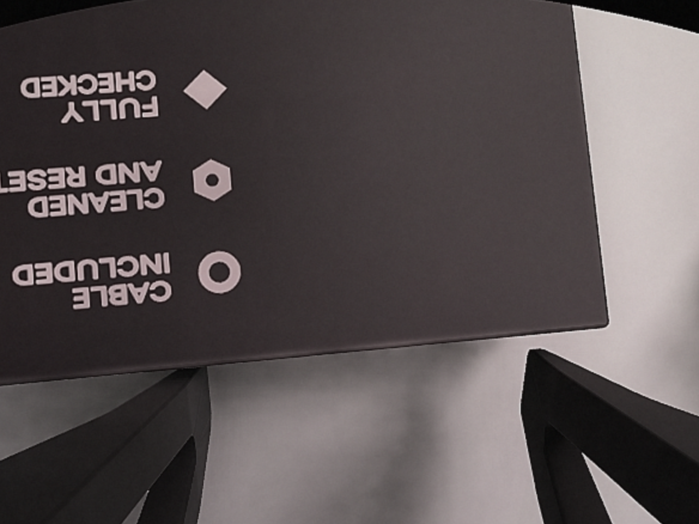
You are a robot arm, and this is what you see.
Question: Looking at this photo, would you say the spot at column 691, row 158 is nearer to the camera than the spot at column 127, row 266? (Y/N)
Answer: N

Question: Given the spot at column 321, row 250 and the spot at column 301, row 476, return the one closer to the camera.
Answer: the spot at column 321, row 250

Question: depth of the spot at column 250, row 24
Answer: 11.8 centimetres

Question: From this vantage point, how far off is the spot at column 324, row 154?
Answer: 11.8 centimetres

